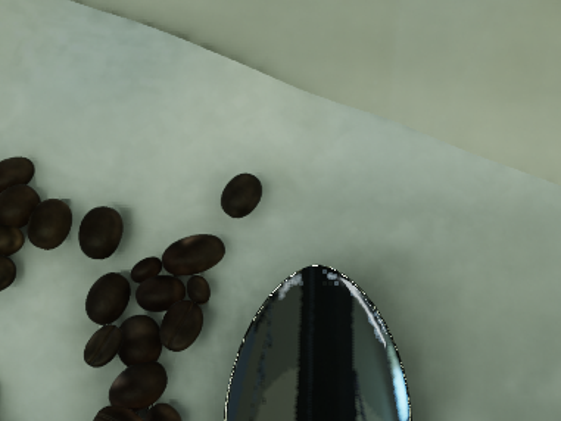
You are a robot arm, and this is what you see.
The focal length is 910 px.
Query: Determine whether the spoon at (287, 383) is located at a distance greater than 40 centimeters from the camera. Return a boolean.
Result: false
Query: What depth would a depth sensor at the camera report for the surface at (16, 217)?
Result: ~18.7 centimeters
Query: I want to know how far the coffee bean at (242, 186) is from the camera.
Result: ~19.0 centimeters
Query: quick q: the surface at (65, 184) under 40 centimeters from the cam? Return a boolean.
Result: true
